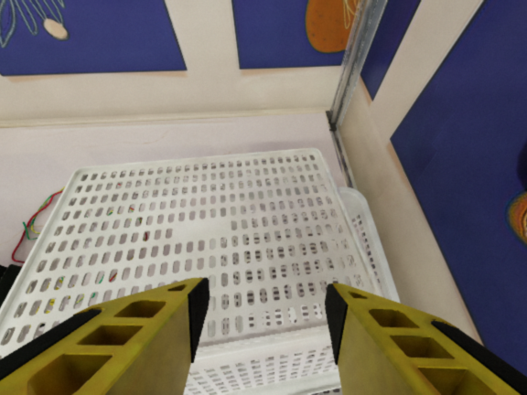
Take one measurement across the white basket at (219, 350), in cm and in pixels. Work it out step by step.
Real size ≈ 28.0 cm
Opposite edges: (20, 271), (374, 271)
Size in pixels = 374 - 20 = 354 px
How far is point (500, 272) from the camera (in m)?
0.24
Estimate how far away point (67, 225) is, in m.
0.20
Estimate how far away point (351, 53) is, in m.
0.49
